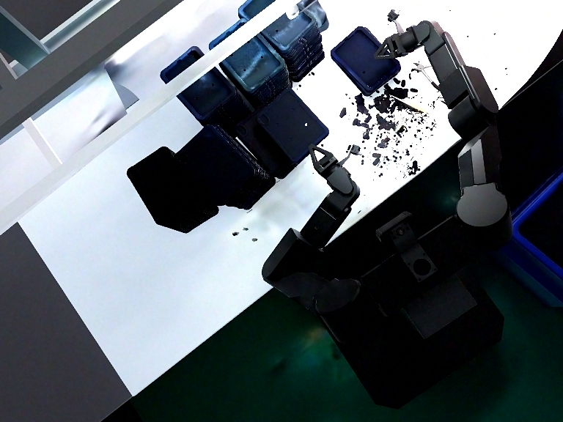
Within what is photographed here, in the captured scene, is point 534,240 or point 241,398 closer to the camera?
point 534,240

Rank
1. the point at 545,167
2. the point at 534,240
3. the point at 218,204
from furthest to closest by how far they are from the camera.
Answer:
the point at 545,167 → the point at 534,240 → the point at 218,204

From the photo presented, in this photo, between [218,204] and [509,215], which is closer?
[509,215]

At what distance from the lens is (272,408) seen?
245.3 centimetres

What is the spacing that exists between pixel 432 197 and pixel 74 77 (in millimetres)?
1823

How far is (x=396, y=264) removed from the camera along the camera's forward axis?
1300 mm

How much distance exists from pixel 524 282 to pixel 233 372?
4.333ft

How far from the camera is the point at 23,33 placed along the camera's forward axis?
1433 mm

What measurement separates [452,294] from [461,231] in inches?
7.25

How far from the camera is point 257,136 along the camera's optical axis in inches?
70.05

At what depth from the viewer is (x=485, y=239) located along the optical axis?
4.310 ft

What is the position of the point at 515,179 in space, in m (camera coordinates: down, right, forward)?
(-0.143, 1.054, 2.516)

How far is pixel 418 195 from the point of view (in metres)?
2.55

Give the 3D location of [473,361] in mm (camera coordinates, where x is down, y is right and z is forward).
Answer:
(646, 825, 2399)

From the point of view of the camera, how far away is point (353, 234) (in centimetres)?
255.0

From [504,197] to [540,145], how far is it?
141.4cm

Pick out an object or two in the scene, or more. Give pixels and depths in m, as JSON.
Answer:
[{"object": "phone case", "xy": [289, 119], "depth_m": 1.705}, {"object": "long straight rail", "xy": [175, 84], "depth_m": 1.520}]

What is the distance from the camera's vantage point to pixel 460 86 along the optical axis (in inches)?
61.12
